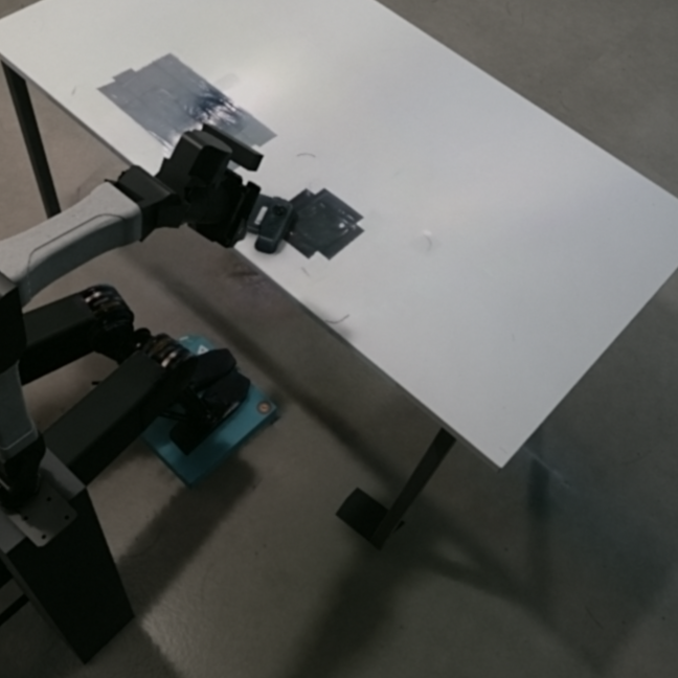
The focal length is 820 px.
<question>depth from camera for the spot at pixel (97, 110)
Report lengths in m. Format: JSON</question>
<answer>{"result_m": 1.64}</answer>
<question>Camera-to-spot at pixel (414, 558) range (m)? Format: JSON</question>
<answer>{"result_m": 2.00}</answer>
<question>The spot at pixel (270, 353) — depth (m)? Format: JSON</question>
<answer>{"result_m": 2.27}</answer>
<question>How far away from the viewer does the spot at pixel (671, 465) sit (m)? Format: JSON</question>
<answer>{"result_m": 2.22}</answer>
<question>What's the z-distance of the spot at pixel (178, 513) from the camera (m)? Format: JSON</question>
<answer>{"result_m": 2.00}</answer>
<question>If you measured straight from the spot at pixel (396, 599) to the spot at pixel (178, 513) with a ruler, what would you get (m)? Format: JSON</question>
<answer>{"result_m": 0.56}</answer>
